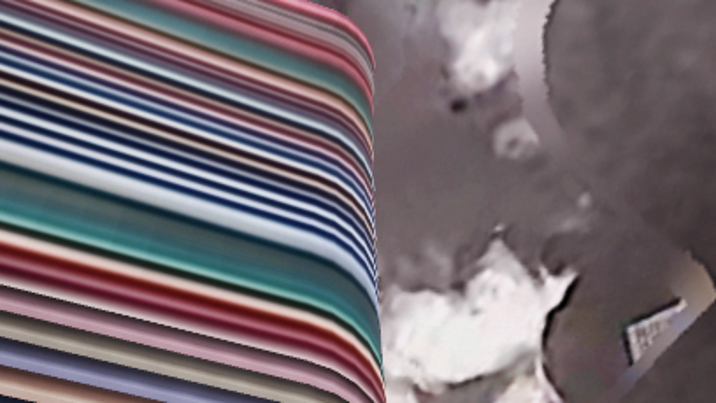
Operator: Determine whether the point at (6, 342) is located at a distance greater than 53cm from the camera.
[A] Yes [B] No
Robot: [B] No
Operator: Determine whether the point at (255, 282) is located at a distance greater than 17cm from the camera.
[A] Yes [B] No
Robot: [A] Yes
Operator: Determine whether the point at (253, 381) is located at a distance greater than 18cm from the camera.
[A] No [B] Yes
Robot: [B] Yes
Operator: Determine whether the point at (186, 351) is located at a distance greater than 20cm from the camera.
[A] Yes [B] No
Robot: [A] Yes
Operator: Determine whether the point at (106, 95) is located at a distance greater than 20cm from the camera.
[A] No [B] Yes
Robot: [B] Yes
